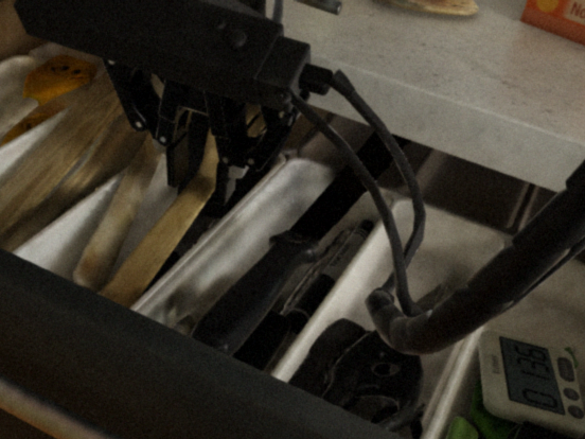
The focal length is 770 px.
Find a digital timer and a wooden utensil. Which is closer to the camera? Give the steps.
Digital timer: pixel (542, 388), depth: about 49.8 cm
Wooden utensil: pixel (83, 132), depth: about 62.6 cm
Compare the depths: 49.8 < 62.6
Answer: digital timer
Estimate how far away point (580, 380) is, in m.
0.536
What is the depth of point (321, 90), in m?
0.357
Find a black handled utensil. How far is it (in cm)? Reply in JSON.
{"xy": [288, 255], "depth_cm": 50.5}
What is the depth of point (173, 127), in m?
0.513
